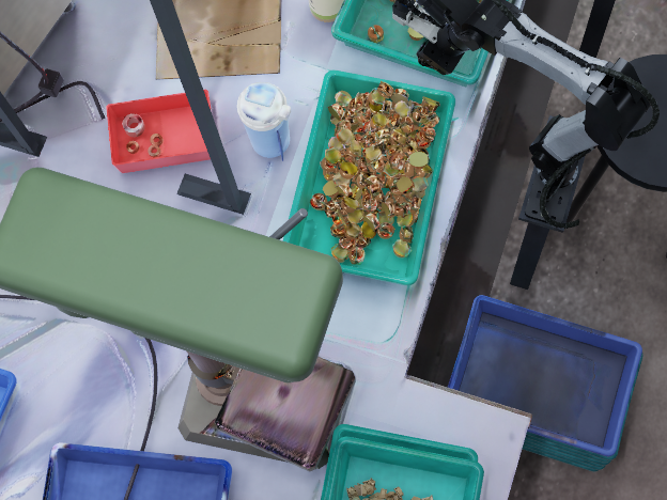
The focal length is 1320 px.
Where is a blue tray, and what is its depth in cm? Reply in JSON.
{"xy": [582, 372], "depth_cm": 280.6}
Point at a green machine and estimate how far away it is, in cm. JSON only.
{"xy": [128, 247], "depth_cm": 161.9}
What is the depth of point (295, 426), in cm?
208.9
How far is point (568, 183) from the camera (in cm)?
239.7
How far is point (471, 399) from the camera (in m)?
2.31
